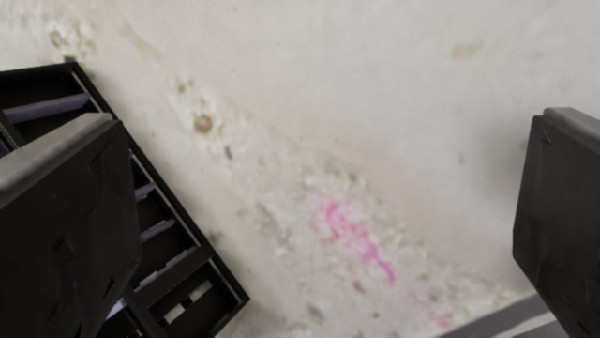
Report the depth value at the flat purple-gray slat at (147,235). Measure in centimetres.
20.5cm

Check whether point (566,227) lies at a greater depth than point (192,221).
no

In this picture, how far from the camera is point (68,100), in centimetres?
20.8cm

Could you estimate how far point (19,69) is from the camera, in centimetres?
19.7cm

distance the flat purple-gray slat at (147,235) and point (65,66)
Measure in centimetres.
8.2cm

Report the depth value at point (127,294). Measure in centimetres.
17.9cm

